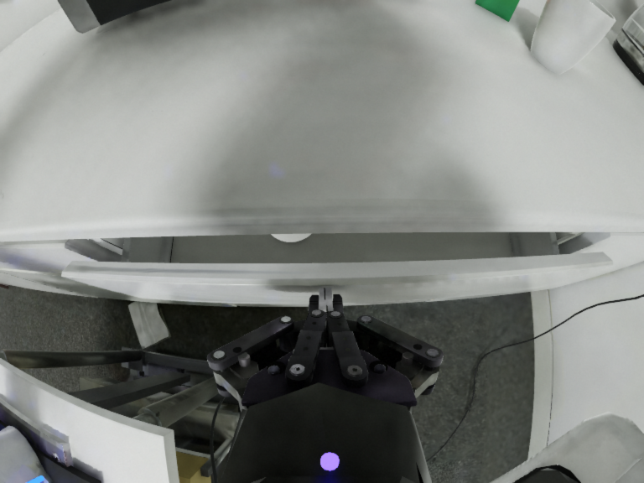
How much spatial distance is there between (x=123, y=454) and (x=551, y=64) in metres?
0.66

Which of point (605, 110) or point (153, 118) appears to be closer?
point (153, 118)

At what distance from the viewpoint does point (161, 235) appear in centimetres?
16.5

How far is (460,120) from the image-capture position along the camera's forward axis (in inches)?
6.71

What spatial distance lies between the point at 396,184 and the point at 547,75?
249mm

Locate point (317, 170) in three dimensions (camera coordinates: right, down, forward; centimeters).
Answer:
(-0.3, -3.9, 15.6)

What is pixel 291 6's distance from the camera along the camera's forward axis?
0.701 feet

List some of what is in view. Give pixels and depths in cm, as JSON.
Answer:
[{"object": "white cup", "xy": [554, 39], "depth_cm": 16.5}]

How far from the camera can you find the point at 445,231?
0.17 meters

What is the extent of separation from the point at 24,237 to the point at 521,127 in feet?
1.42

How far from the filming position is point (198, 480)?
390 millimetres

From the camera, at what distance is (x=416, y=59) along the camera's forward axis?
0.621ft

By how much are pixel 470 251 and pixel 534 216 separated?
0.21m

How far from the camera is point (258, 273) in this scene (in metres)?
0.21

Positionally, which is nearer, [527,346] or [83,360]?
[83,360]

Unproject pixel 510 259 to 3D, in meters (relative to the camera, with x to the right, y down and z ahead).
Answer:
(0.170, 0.016, 0.219)

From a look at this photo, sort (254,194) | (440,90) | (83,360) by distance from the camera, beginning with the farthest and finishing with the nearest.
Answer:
1. (83,360)
2. (440,90)
3. (254,194)

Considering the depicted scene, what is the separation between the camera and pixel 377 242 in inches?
13.98
